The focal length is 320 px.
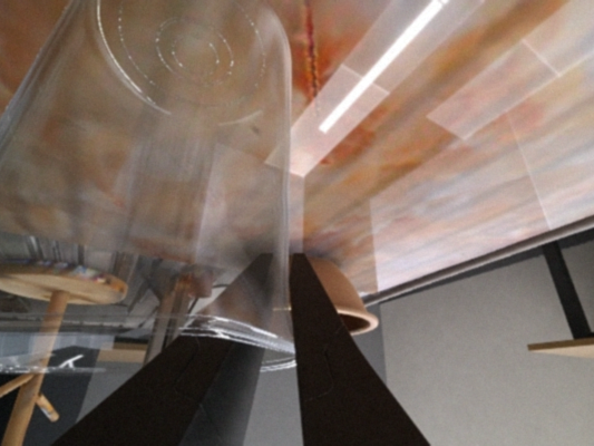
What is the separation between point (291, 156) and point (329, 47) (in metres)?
0.082

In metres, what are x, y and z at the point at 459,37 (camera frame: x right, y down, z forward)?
(0.074, -0.084, 0.142)

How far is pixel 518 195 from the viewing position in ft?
0.830

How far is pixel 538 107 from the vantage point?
0.570 feet

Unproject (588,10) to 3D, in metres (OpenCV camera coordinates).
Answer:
(0.122, -0.089, 0.128)

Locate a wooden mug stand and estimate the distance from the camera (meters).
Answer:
(28, 389), 0.409 meters

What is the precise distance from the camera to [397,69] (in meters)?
0.158

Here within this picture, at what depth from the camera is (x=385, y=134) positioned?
19.8cm

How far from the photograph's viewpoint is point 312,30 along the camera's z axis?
14.3cm

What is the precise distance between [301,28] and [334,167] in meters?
0.102

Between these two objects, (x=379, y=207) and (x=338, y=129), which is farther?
(x=379, y=207)

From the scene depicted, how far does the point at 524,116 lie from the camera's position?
180 mm

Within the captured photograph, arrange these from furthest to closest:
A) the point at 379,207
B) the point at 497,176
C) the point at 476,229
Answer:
the point at 476,229, the point at 379,207, the point at 497,176

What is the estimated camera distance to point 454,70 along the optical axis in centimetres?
15.7

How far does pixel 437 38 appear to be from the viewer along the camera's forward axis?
0.143 m

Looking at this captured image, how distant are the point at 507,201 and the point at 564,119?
0.093 m

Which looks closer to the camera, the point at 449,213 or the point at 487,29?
the point at 487,29

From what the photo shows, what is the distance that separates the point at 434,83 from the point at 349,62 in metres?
0.046
